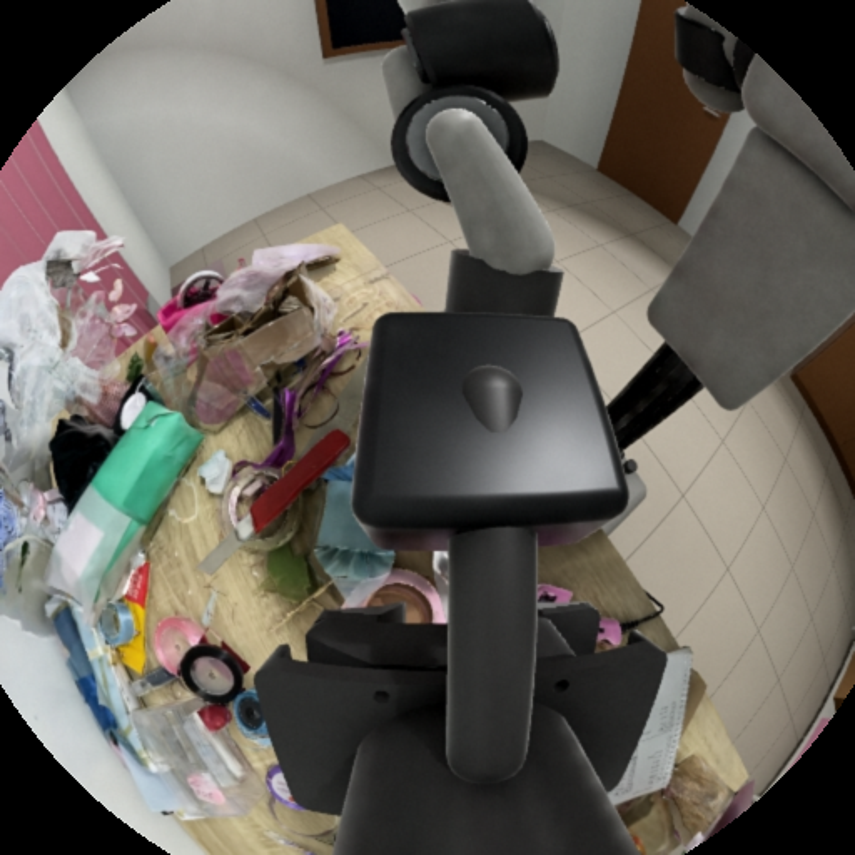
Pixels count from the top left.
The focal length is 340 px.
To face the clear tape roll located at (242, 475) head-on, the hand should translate 216 millimetres to the left and 56 millimetres up.
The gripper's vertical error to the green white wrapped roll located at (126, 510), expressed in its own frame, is 13 millimetres up.
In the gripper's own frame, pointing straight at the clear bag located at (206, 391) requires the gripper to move up.
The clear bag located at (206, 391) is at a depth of 344 millimetres.
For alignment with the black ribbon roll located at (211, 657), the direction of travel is left.
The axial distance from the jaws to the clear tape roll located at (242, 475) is 182 millimetres.
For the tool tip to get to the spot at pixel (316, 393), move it 142 millimetres to the left, 153 millimetres up and 223 millimetres forward.
